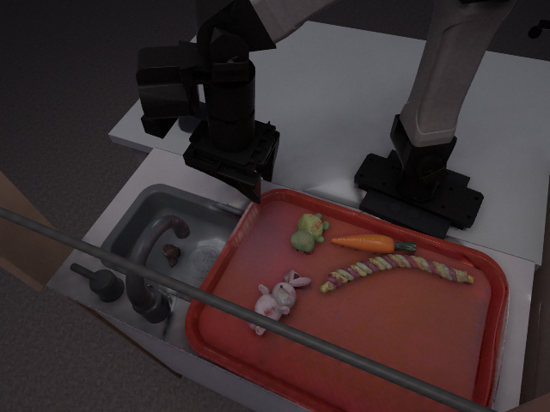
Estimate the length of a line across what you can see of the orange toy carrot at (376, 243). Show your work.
Physical size ≈ 11.7 cm
Opposite edges: (336, 243), (415, 243)
Size in the image = 415 − 336 = 79 px
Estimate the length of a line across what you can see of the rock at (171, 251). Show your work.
Physical size ≈ 3.8 cm
Opposite edges: (166, 243), (177, 261)
Size in the image = √((177 − 166)² + (261 − 243)²) = 21 px
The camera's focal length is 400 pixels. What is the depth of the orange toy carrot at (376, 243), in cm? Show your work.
Distance from the camera = focal length × physical size / size in the image = 400 × 11.7 / 79 = 59.2 cm
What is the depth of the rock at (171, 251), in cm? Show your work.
Distance from the camera = focal length × physical size / size in the image = 400 × 3.8 / 21 = 72.4 cm
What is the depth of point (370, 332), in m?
0.551
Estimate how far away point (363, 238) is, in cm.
60.7
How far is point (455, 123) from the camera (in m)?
0.507
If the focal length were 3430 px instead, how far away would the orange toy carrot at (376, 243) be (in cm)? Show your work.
Distance from the camera = focal length × physical size / size in the image = 3430 × 11.7 / 79 = 508.0 cm
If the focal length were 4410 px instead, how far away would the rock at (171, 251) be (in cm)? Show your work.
Distance from the camera = focal length × physical size / size in the image = 4410 × 3.8 / 21 = 798.0 cm
